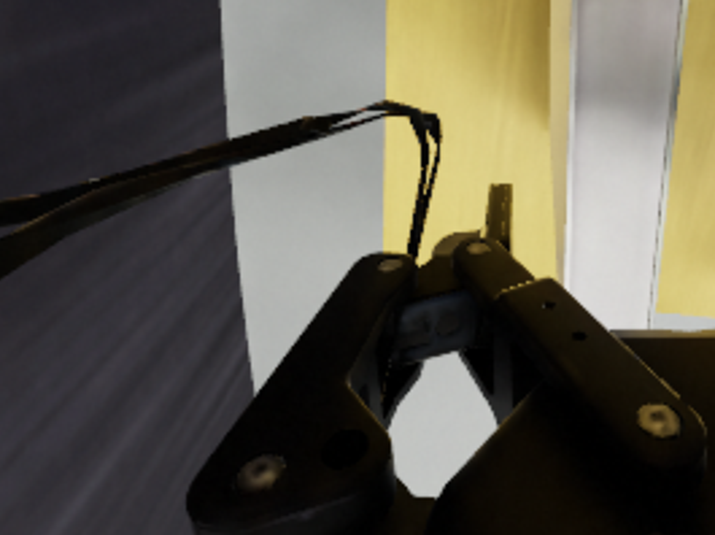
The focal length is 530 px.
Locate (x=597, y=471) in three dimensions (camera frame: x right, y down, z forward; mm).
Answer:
(32, 25, 71)

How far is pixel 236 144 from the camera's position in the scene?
104 mm

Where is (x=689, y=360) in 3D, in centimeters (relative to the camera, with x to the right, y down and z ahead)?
(5.4, 1.5, 8.1)

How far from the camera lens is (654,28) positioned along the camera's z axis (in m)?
0.127

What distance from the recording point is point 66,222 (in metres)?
0.084

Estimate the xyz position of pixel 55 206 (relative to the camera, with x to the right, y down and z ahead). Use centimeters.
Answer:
(-3.8, -1.1, 8.9)

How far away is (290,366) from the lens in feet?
0.317

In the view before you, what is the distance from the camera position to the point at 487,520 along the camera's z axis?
7.0cm

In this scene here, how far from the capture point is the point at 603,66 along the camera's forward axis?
13.8 cm

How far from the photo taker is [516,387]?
0.327 feet

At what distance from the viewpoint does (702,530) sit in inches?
2.42

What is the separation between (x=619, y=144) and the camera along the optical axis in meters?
0.152
